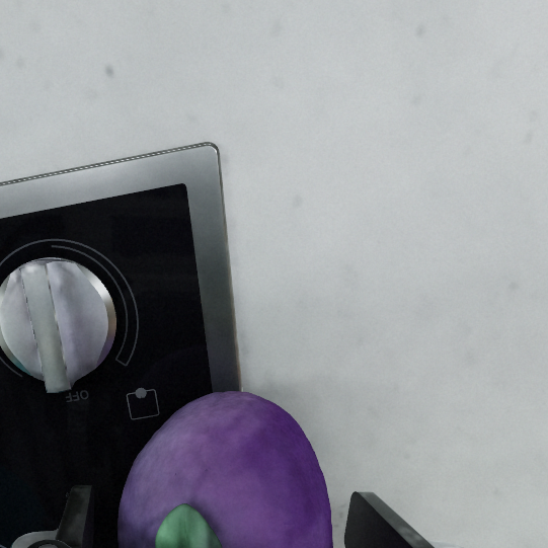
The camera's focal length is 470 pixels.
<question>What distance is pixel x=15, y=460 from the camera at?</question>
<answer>14.5 cm.</answer>
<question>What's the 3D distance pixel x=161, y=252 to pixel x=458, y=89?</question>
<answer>10.0 cm.</answer>
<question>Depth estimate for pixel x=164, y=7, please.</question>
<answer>15.8 cm.</answer>
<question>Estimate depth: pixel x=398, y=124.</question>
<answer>18.1 cm.</answer>
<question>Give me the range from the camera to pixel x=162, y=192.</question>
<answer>15.6 cm.</answer>
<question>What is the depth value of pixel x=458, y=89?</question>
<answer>18.6 cm.</answer>
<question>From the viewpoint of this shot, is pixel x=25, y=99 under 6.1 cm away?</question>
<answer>No.</answer>
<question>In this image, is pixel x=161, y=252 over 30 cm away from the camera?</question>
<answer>No.</answer>
